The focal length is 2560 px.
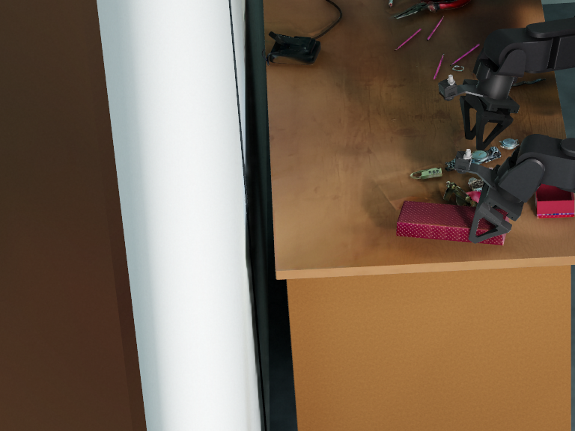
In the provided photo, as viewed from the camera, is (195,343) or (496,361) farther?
(496,361)

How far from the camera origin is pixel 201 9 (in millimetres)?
3416

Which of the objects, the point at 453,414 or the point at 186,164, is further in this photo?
the point at 453,414

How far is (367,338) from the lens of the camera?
4.378m

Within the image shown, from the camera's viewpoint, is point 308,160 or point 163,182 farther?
point 308,160

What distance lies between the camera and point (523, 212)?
14.367ft

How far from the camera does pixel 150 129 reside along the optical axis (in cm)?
238.0

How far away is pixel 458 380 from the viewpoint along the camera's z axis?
4.430 meters

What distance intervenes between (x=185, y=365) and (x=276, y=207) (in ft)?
5.808

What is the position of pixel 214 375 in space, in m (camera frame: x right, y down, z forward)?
(-0.092, 0.201, 3.221)

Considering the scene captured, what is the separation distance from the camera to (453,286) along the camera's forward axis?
4321mm

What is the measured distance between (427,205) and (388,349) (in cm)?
26.6

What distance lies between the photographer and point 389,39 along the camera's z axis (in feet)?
16.094

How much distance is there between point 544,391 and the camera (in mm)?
4446

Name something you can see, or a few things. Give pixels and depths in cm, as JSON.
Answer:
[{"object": "maroon dotted box lid", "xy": [422, 225], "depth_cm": 426.7}, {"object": "pliers", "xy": [433, 3], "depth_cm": 497.8}]

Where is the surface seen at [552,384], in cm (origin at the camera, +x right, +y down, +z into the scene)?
(46.1, 29.5, 443.8)

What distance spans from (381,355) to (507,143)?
1.508ft

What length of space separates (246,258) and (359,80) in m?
0.509
